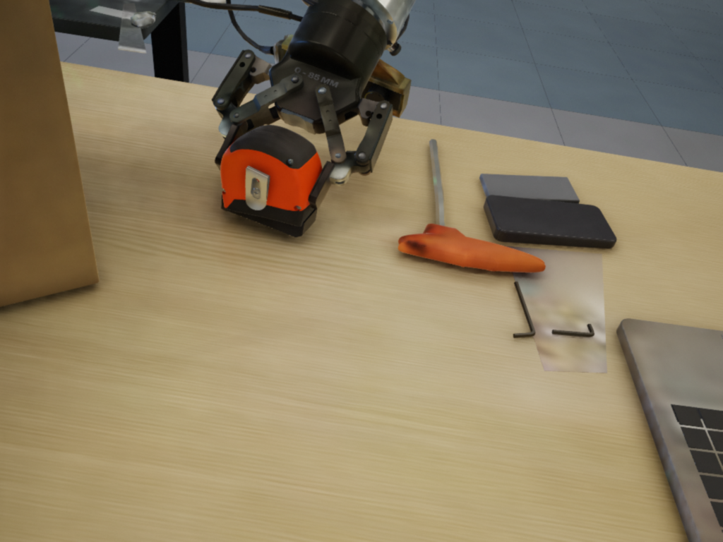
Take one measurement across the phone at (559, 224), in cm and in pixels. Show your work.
True span ~ 12.1 cm
Opposite edges: (486, 217), (612, 229)
Span in the image = sqrt((612 - 486)**2 + (229 - 217)**2) = 127 px
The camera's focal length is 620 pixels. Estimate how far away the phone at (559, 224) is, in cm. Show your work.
Depth = focal length * true span / span in the image = 620 * 12.1 / 127 = 59.1 cm
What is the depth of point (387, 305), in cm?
48.6
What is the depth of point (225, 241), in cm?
51.8
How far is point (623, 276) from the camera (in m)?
0.55
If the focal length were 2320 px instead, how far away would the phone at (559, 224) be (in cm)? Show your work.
Depth = focal length * true span / span in the image = 2320 * 12.1 / 127 = 221.0 cm
